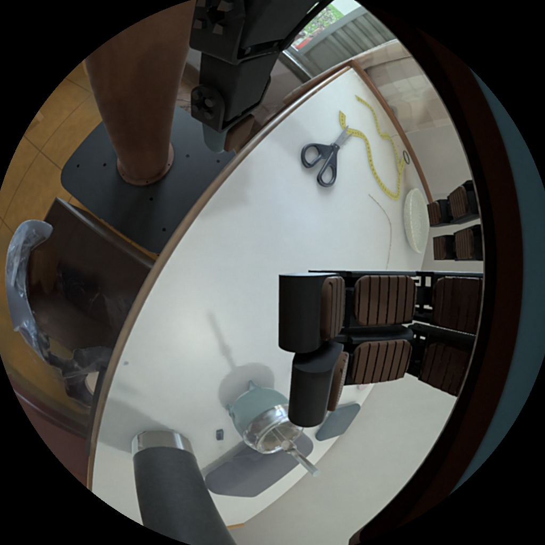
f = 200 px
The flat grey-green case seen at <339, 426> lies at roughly 352 mm from the camera.
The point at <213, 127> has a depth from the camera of 62 mm.
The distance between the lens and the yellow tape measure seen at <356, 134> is 293 mm.
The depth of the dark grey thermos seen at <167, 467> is 120 mm.
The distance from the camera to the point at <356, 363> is 61 mm.
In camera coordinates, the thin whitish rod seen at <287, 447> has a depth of 119 mm.
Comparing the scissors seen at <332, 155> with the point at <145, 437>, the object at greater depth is the scissors seen at <332, 155>.
